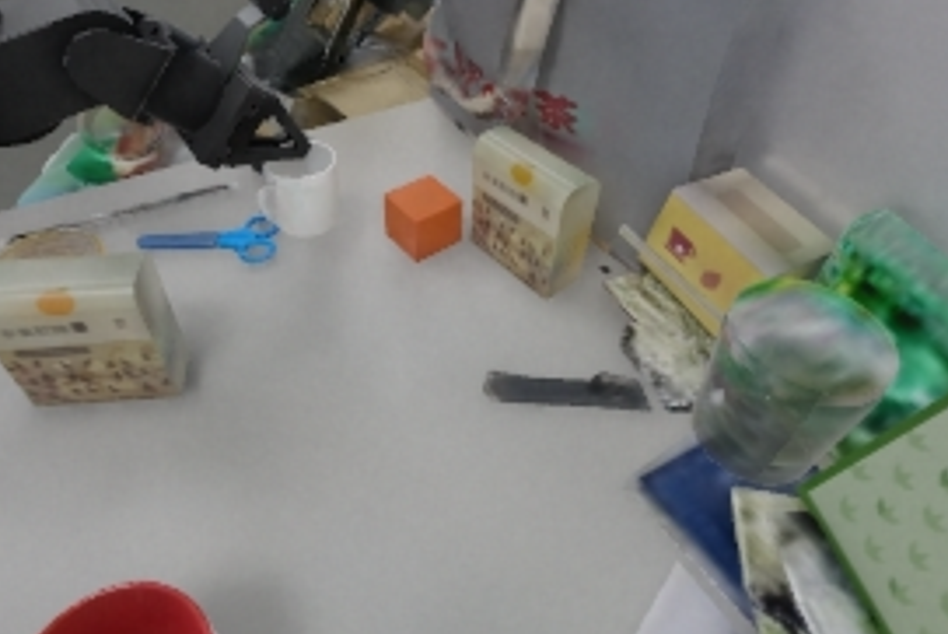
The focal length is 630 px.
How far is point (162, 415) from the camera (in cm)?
45.0
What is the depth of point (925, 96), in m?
0.40
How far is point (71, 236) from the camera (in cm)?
55.3
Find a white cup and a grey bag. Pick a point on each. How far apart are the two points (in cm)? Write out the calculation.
White cup: pixel (313, 194), depth ≈ 50.5 cm
Grey bag: pixel (529, 64), depth ≈ 46.7 cm
Offset in the image plane ≈ 19.1 cm
Depth offset = 50.5 - 46.7 = 3.8 cm
Total distance = √(offset in the image plane² + depth offset²) = √(19.1² + 3.8²) = 19.5 cm
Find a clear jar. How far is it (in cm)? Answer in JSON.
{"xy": [802, 394], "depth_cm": 34.2}
